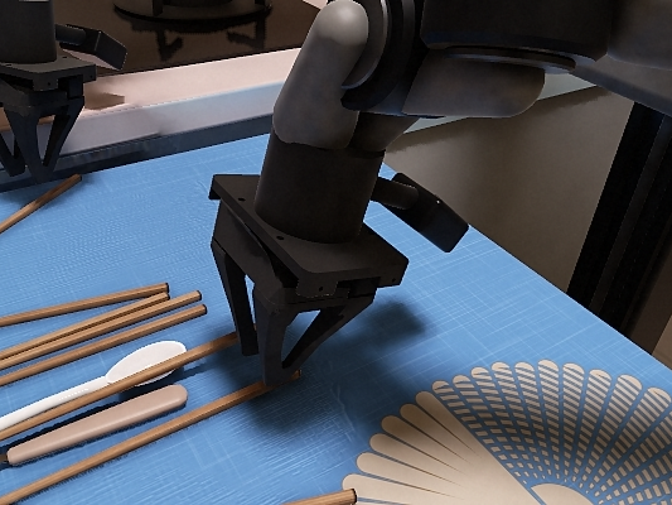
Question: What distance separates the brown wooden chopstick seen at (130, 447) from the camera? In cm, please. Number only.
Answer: 34.2

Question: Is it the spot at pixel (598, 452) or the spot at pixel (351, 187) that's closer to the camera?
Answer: spot at pixel (351, 187)

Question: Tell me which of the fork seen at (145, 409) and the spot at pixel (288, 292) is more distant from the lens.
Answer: fork seen at (145, 409)

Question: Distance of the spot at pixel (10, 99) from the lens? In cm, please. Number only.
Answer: 45.8

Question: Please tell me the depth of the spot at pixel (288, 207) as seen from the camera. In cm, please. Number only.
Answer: 28.8

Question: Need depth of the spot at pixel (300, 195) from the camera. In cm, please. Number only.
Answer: 28.4

